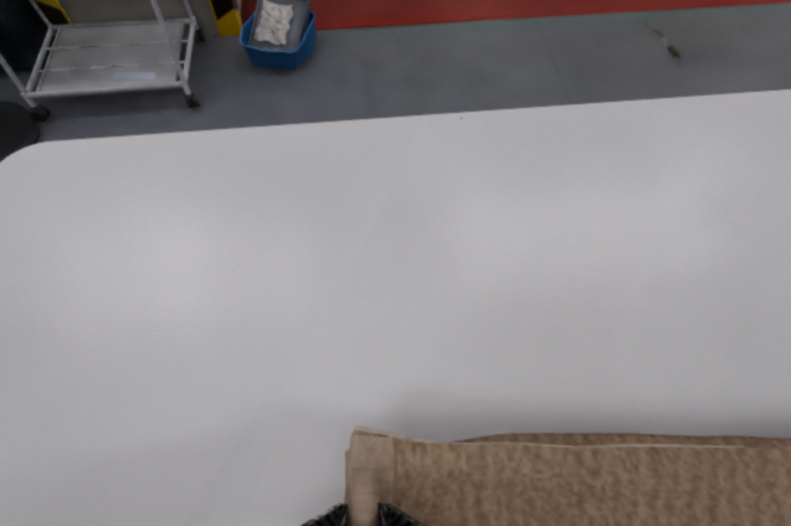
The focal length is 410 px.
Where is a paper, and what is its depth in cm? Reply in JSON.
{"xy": [281, 16], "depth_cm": 154.1}
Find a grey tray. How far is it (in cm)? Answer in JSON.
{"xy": [299, 20], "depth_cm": 156.3}
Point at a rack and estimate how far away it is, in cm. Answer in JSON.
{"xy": [153, 61], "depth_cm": 147.8}
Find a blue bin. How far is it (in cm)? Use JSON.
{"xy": [278, 56], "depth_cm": 152.1}
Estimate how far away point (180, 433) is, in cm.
22.2
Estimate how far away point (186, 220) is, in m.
0.283
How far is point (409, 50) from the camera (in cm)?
164.0
